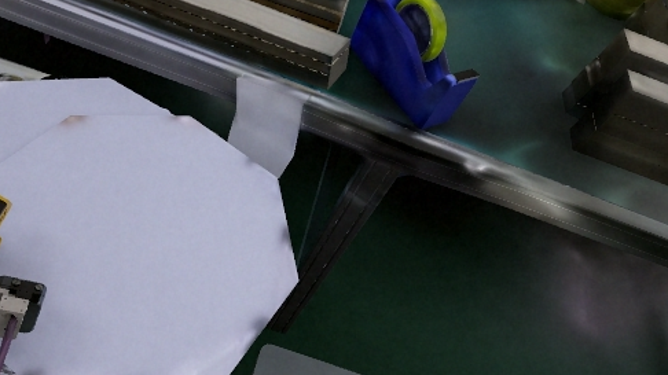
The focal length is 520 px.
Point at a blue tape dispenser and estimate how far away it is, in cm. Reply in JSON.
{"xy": [425, 84], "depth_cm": 74.6}
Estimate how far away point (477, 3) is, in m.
1.03
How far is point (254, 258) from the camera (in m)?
0.62
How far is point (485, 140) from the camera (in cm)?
80.7
